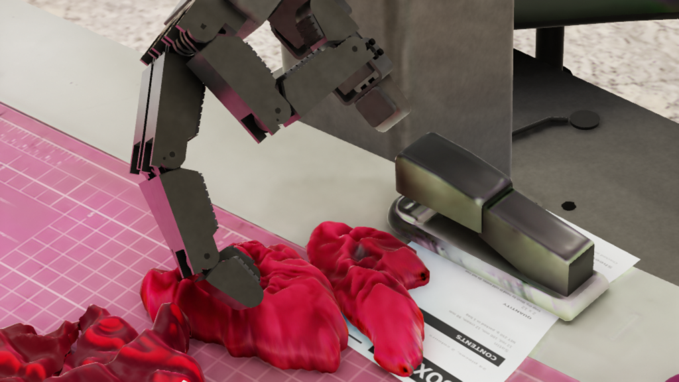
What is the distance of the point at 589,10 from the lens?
1.544 metres

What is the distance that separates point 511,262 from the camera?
862mm

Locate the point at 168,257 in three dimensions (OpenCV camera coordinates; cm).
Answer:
(-9.3, 3.6, 90.0)

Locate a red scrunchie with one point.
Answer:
[373,276]

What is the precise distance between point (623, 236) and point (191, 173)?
2.197ft

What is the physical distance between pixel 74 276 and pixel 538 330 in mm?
251

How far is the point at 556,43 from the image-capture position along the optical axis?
184.3 cm

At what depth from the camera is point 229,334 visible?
0.832 meters

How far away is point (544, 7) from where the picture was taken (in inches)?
60.78

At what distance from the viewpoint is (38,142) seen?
0.993 meters

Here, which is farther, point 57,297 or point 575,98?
point 575,98

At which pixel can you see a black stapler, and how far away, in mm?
(462, 214), 867 mm

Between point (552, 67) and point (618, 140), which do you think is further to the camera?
point (552, 67)

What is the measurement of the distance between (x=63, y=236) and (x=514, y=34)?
158.5 cm

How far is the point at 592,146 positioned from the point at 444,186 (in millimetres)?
654

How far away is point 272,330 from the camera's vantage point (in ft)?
2.704

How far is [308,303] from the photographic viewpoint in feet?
2.729

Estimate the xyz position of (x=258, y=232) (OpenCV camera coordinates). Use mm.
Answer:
(-45, 23, 914)

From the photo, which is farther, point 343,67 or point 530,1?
point 530,1
